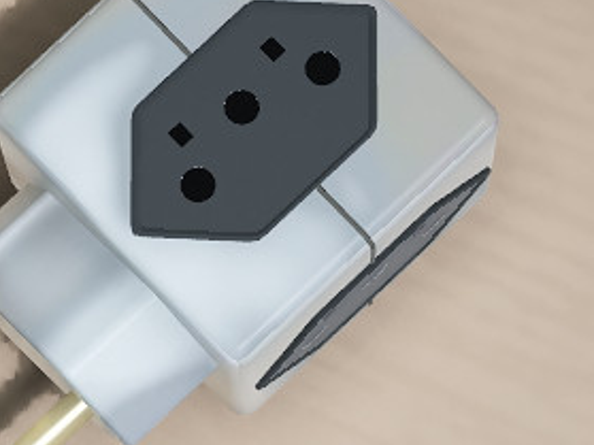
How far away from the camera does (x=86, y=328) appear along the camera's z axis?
56.5 cm

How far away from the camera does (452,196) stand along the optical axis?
1.884 feet

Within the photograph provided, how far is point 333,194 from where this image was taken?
1.840ft

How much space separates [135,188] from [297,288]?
2.1 cm

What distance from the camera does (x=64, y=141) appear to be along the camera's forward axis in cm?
56.2

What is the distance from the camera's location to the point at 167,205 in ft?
1.838

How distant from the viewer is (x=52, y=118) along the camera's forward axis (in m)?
0.563

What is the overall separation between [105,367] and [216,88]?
3.3 centimetres

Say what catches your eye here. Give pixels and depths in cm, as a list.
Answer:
- white plug adapter (184, 179): 56.1 cm

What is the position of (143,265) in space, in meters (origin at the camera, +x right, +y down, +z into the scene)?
(-0.017, 0.005, 0.560)

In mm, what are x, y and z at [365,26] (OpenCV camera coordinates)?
(8, -22, 564)

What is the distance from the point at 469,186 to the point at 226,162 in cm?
3.2

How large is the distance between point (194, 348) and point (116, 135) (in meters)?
0.026

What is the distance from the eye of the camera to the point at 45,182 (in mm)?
568

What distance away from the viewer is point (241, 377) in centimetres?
56.8
